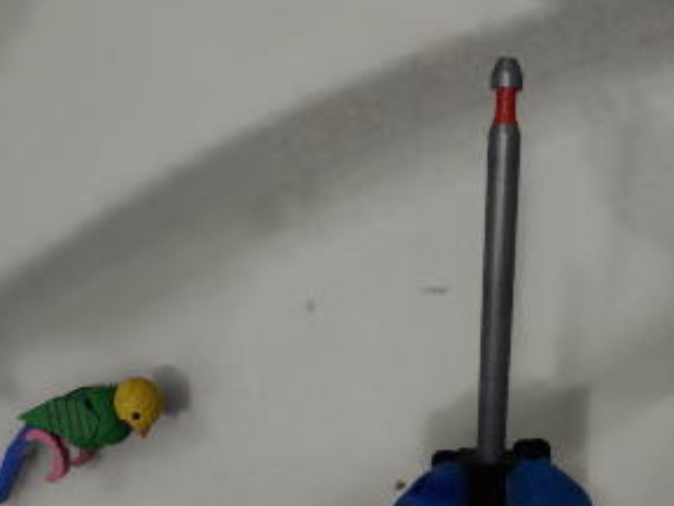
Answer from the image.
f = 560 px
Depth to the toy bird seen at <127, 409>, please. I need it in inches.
Approximately 7.8 inches.
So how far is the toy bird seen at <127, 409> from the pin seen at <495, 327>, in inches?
5.6 inches or so.
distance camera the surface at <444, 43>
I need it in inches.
Close to 8.8 inches.
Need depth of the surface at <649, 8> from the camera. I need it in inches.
Approximately 8.6 inches.
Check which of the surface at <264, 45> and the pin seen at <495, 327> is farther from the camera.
That would be the surface at <264, 45>.
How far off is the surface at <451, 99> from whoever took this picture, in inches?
8.8 inches.
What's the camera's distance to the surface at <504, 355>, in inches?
About 5.2 inches from the camera.
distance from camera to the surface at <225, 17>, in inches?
Somewhere near 9.2 inches.
